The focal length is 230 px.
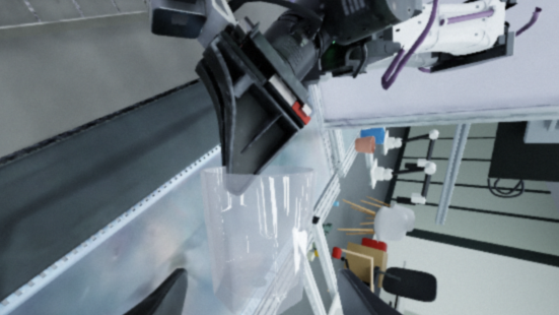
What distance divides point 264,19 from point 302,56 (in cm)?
41.0

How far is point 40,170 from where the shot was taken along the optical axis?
0.224 m

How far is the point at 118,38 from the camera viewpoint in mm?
285

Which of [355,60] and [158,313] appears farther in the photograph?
[355,60]

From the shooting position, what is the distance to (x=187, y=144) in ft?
1.222

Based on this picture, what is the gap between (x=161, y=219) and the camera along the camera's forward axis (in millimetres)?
344

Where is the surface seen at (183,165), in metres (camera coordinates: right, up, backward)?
(-0.162, -0.013, -0.364)

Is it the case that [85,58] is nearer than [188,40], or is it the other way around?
[85,58]

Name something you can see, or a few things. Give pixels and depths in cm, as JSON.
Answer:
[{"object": "clear cup", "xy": [269, 240], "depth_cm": 13.3}]

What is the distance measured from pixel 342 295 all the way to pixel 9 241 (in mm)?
317

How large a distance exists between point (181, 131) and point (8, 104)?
19.0cm

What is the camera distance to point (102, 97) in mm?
272

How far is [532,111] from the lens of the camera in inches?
22.29

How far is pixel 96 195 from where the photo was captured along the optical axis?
26.7 cm

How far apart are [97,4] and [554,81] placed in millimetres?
865

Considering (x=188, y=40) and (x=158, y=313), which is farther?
(x=188, y=40)

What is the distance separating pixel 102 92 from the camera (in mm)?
272

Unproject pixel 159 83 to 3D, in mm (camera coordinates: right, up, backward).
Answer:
(-183, 112, -333)
